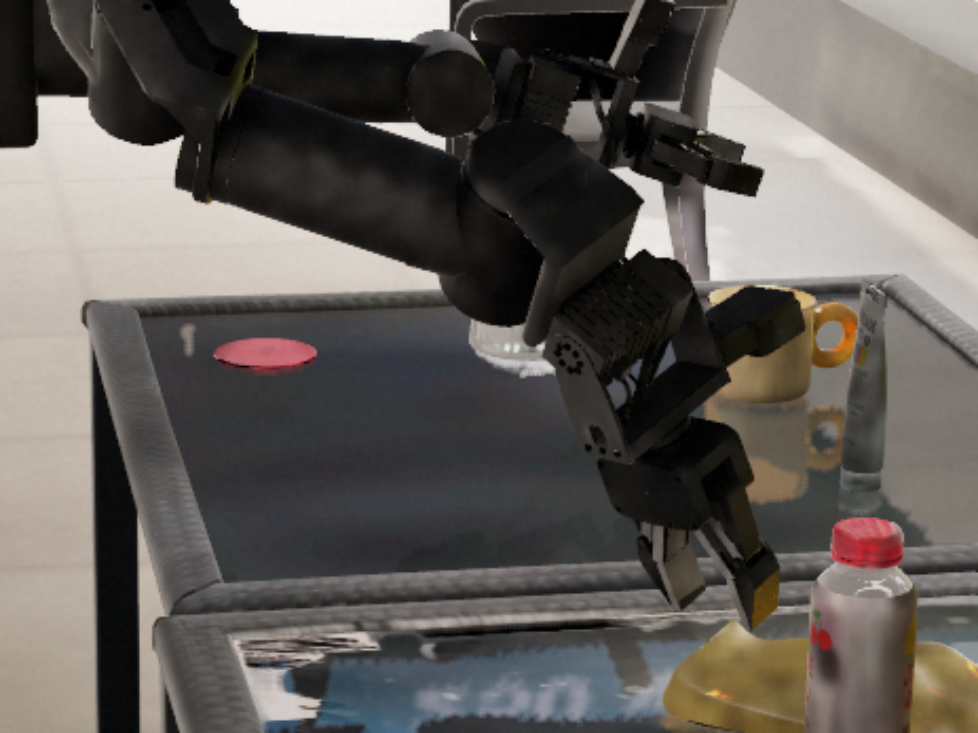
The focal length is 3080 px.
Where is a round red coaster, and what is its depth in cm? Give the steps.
Location: (277, 358)
Opposite edges: (215, 353), (316, 353)
Size in the image = 316 - 215 = 101 px
Actual size ~ 9.1 cm
Depth = focal length * actual size / size in the image = 3080 * 9.1 / 101 = 277.5 cm
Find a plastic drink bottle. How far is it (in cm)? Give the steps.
Location: (864, 664)
Opposite edges: (809, 646), (914, 652)
Size in the image = sqrt((914 - 809)**2 + (652 - 646)**2) = 105 px
Actual size ~ 6.1 cm
Depth = focal length * actual size / size in the image = 3080 * 6.1 / 105 = 178.9 cm
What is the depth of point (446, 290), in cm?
192.4
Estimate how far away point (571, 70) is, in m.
2.733
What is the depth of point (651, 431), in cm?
188.5
